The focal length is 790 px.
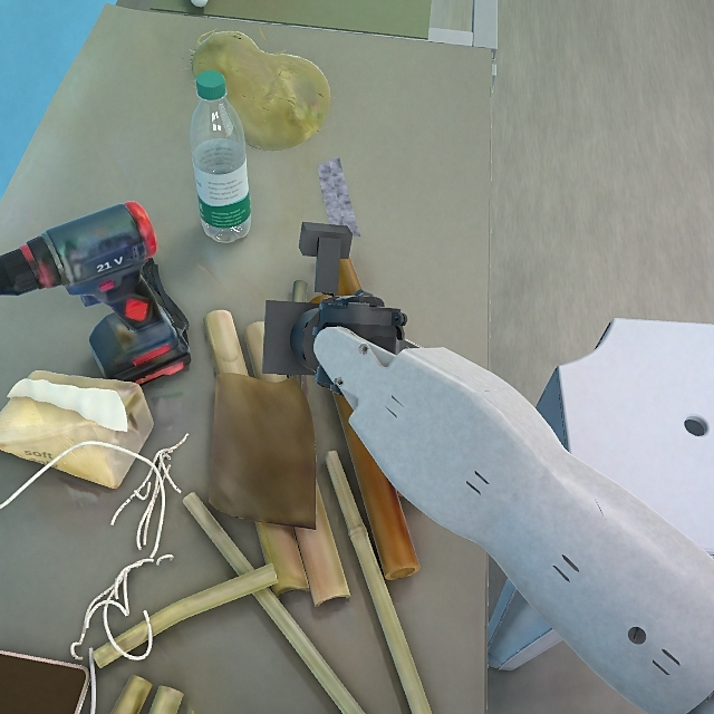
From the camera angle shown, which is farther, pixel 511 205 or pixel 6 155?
pixel 511 205

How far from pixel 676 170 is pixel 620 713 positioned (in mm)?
1560

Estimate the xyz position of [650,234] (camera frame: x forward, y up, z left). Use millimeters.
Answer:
(2185, 336, -808)

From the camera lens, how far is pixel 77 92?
3.734 feet

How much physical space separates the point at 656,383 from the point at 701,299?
3.341 feet

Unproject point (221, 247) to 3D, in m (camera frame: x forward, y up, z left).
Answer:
(0.993, 0.137, 0.169)

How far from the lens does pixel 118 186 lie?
1.044m

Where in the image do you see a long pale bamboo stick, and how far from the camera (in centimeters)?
[334,691], 68.9 centimeters

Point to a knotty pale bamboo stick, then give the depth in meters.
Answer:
(392, 632), 0.716 meters

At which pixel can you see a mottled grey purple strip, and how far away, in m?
(334, 198), 1.051 m

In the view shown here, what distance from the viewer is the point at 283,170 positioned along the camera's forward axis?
3.539 ft

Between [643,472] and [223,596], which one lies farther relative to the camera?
[643,472]

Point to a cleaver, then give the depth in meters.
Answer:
(250, 489), 0.788 meters

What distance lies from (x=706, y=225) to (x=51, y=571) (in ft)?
6.620

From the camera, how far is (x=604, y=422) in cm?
112.4

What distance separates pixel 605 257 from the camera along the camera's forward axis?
2.128 m

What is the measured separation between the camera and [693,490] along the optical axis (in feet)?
3.510

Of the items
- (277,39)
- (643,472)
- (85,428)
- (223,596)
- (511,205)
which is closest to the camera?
(223,596)

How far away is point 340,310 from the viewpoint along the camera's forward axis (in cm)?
57.0

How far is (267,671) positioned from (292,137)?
27.80 inches

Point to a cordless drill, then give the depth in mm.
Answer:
(88, 253), 702 mm

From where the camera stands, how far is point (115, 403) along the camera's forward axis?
0.772 metres

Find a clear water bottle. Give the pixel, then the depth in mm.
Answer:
[233,202], 939 mm
